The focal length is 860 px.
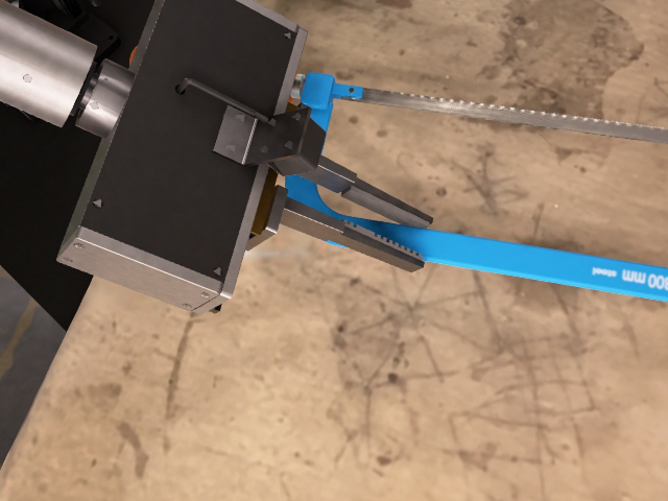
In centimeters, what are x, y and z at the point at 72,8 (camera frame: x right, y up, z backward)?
(-35.2, 32.6, -116.2)

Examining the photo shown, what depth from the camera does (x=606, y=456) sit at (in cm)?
48.1

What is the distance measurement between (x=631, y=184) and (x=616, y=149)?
0.025 metres

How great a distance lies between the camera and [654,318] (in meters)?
0.506

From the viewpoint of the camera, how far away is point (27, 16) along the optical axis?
398mm

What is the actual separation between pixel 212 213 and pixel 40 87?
97 millimetres

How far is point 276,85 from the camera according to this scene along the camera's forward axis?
451mm

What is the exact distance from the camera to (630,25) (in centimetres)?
57.9

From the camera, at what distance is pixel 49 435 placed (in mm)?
523

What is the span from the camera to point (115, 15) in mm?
1239

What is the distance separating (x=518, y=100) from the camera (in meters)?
0.569

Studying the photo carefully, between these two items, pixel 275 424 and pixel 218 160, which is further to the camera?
pixel 275 424

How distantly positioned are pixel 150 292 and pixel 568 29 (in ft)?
1.118

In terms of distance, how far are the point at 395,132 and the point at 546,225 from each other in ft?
0.383

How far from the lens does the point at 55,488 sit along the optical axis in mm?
511

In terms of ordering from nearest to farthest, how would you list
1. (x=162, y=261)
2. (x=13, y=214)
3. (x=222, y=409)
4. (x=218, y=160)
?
(x=162, y=261)
(x=218, y=160)
(x=222, y=409)
(x=13, y=214)

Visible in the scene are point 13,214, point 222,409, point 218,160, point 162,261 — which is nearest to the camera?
point 162,261

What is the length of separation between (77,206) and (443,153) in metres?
0.245

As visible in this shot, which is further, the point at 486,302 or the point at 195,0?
the point at 486,302

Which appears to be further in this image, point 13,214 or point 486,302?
point 13,214

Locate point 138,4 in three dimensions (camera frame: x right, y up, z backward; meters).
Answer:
(-0.282, 0.354, -1.241)

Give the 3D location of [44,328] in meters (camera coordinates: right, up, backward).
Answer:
(-0.485, -0.130, -1.444)

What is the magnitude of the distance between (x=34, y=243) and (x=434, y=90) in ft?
2.341
